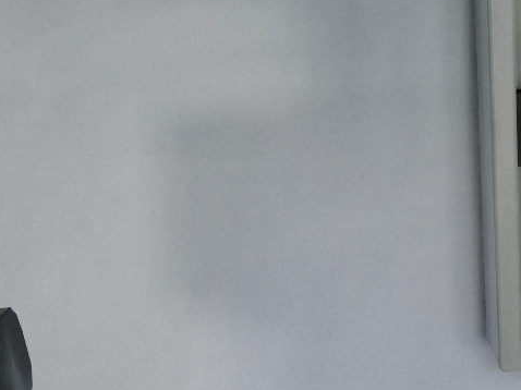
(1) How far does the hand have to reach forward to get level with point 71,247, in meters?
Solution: 0.125 m
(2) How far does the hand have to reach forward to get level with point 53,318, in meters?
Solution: 0.118 m
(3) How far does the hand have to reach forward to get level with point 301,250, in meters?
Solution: 0.126 m
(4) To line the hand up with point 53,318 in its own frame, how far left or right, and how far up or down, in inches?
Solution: 3.7 in left, 4.1 in down
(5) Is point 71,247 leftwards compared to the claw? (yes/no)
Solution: yes
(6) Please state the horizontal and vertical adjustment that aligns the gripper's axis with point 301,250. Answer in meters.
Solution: 0.006 m left, 0.082 m down
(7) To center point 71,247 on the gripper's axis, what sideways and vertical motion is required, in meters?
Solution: 0.084 m left, 0.079 m down
